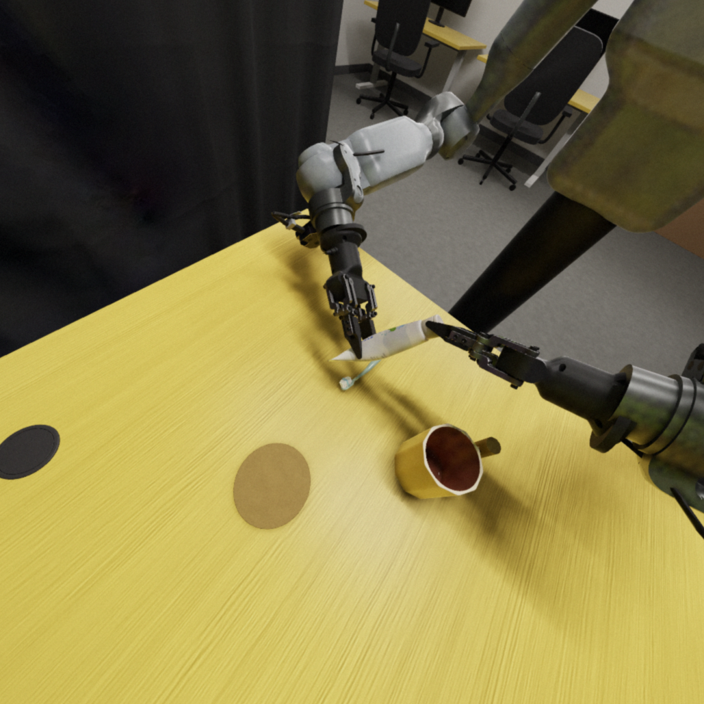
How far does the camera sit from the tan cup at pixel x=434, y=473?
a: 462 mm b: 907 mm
a
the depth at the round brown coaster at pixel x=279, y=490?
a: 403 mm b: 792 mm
a
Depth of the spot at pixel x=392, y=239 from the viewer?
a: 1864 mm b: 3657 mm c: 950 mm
a
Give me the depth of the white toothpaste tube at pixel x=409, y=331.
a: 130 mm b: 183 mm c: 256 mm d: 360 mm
d
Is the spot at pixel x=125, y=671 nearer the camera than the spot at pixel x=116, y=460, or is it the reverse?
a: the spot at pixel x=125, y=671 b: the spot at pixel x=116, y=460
a
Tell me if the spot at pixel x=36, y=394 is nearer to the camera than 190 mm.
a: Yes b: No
b
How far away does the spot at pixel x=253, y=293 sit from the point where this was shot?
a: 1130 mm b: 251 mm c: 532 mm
c
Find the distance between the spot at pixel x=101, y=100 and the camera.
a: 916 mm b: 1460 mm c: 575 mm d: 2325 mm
c
